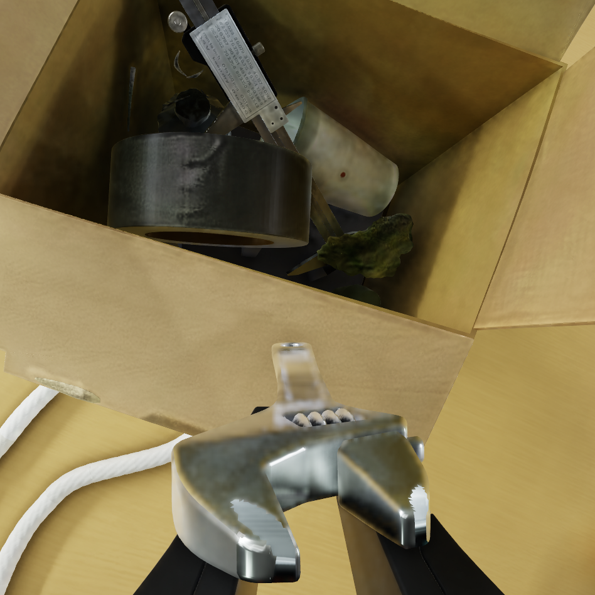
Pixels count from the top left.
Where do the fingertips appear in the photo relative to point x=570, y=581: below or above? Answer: Above.
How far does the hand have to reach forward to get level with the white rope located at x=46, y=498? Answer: ~0.131 m.
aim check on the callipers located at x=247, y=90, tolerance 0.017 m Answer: No.
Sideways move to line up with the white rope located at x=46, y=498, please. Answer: Left 0.200 m.
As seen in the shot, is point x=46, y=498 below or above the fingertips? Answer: Below.
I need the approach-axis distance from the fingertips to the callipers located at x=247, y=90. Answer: ~0.217 m.
